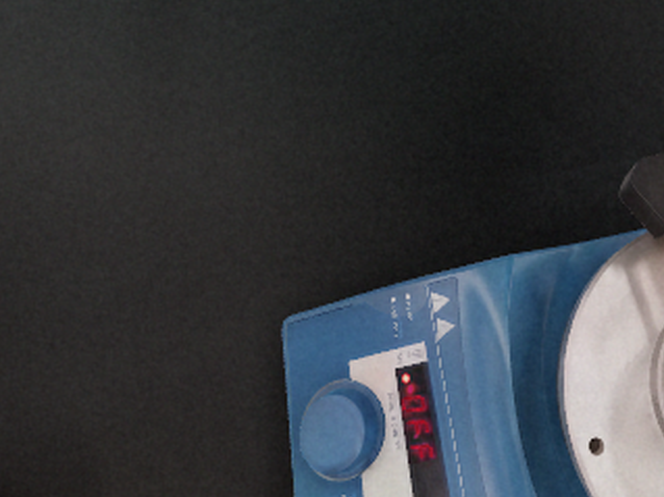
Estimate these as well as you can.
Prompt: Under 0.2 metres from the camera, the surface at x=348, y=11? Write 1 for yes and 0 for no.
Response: 0

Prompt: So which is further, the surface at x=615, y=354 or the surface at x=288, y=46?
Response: the surface at x=288, y=46

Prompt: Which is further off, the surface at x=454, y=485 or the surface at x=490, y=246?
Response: the surface at x=490, y=246

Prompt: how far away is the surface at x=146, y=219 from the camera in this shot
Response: 0.344 metres

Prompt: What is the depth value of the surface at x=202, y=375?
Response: 0.309 metres

